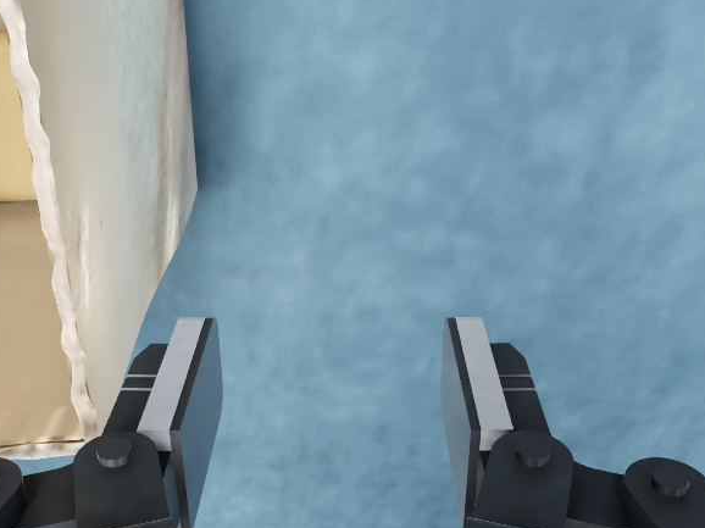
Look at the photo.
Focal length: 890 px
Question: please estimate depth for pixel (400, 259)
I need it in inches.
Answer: 14.6 in

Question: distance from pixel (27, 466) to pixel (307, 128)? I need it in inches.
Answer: 8.6 in

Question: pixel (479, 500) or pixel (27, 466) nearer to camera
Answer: Pixel (479, 500)

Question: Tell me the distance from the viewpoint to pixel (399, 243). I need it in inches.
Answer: 14.5 in

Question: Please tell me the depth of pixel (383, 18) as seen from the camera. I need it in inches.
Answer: 12.8 in

